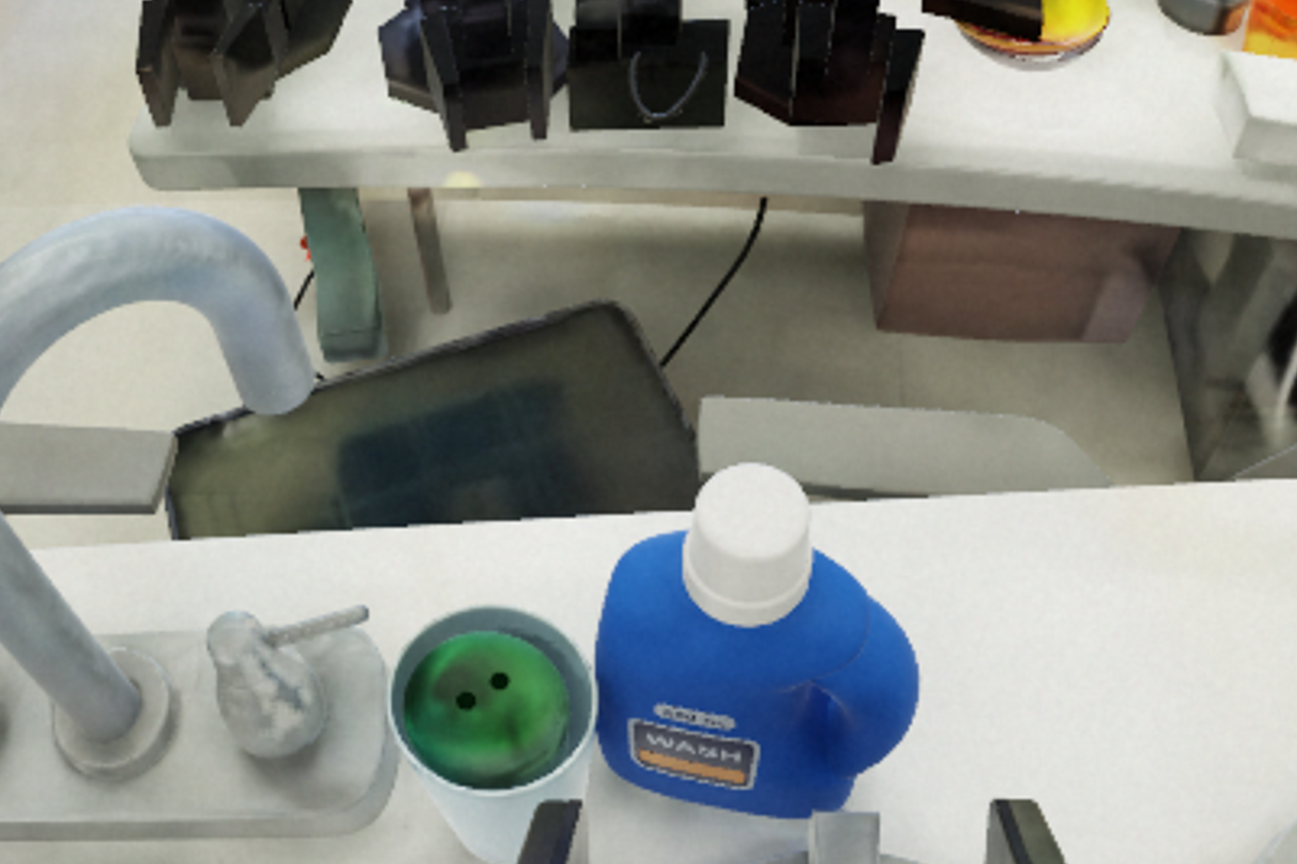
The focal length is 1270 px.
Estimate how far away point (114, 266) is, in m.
0.220
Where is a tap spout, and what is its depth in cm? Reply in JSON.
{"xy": [11, 305], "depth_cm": 20.8}
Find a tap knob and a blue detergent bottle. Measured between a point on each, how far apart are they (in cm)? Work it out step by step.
Tap knob: pixel (253, 674), depth ≈ 28.6 cm
Blue detergent bottle: pixel (797, 707), depth ≈ 27.8 cm
Gap across the image ≈ 12.8 cm
Depth gap = 28.6 − 27.8 = 0.8 cm
Distance = √(gap across the image² + depth gap²) = √(12.8² + 0.8²) = 12.8 cm
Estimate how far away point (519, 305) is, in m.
1.569
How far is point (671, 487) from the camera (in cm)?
127.4
